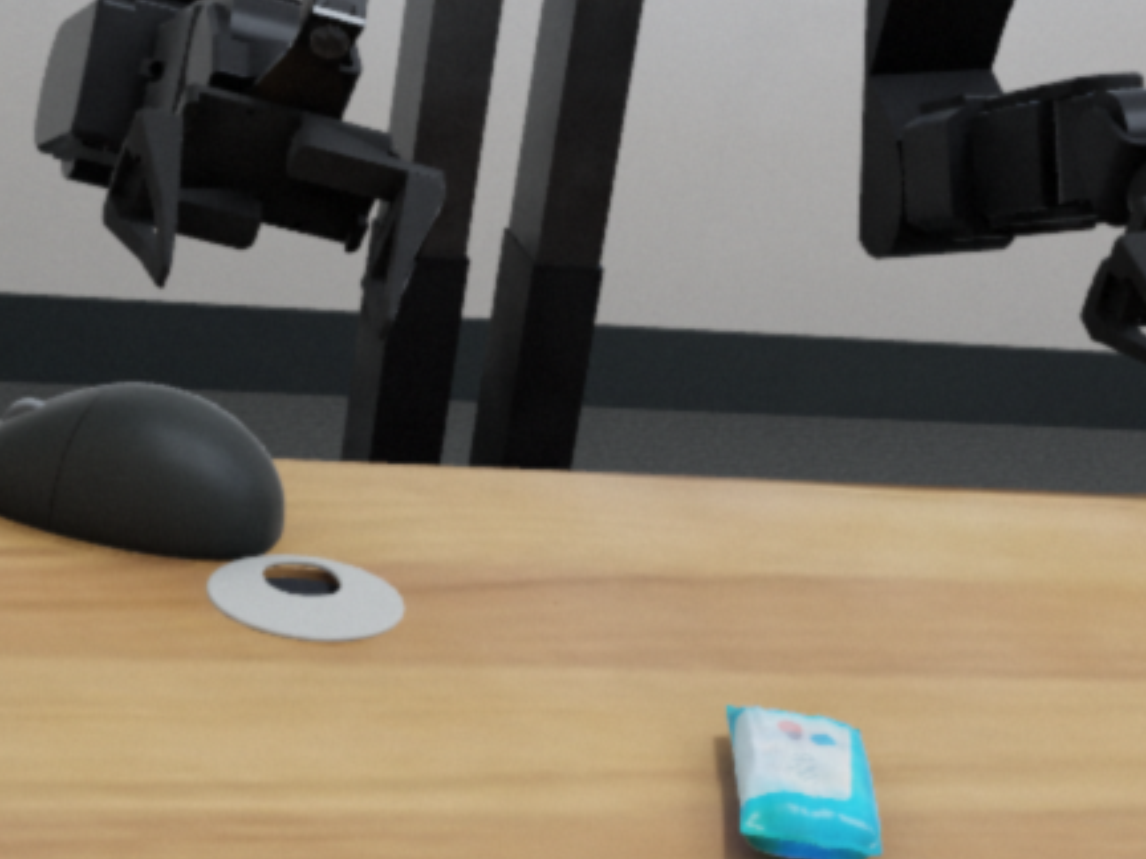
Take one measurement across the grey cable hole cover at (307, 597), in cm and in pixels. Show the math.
Real size: about 6.9 cm
Edges: (206, 597), (400, 597)
Size in pixels = 400 - 206 = 194 px
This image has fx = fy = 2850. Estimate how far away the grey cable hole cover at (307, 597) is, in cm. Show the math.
Depth = focal length * real size / size in pixels = 2850 * 6.9 / 194 = 101.4 cm
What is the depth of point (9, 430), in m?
1.02
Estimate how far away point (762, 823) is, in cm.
86.0
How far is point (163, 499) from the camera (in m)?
1.00
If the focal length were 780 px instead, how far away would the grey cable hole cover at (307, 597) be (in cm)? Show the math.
Depth = focal length * real size / size in pixels = 780 * 6.9 / 194 = 27.7 cm
